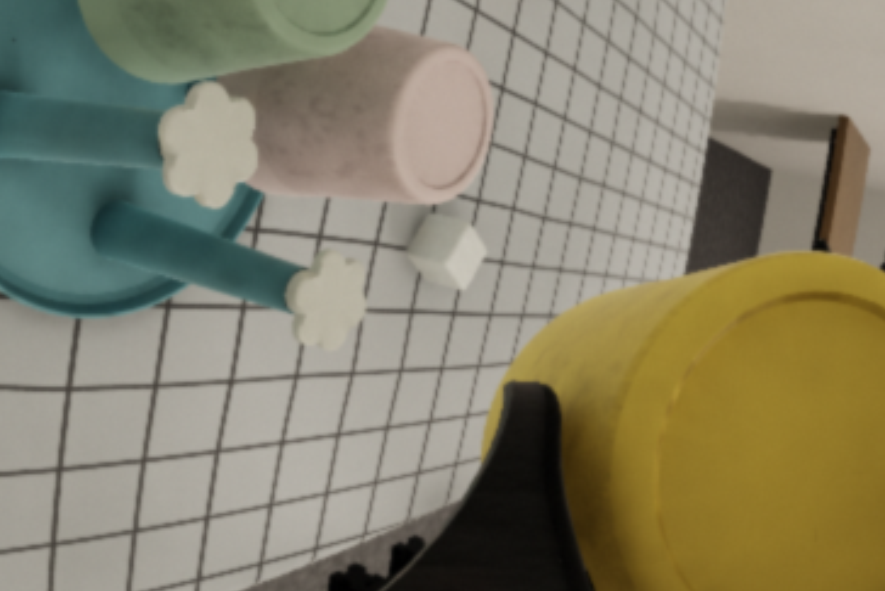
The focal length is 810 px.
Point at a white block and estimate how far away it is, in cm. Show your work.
Position in the image: (451, 239)
Opposite edges: (417, 233), (477, 267)
Size in pixels = √((477 - 417)² + (267 - 233)²) = 69 px
Real size ≈ 4.2 cm
Depth = focal length × real size / size in pixels = 810 × 4.2 / 69 = 49.3 cm
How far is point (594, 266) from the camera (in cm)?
71.0
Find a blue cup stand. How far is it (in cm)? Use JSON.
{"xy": [105, 227], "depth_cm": 31.1}
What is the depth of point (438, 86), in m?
0.263
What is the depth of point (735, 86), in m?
1.858
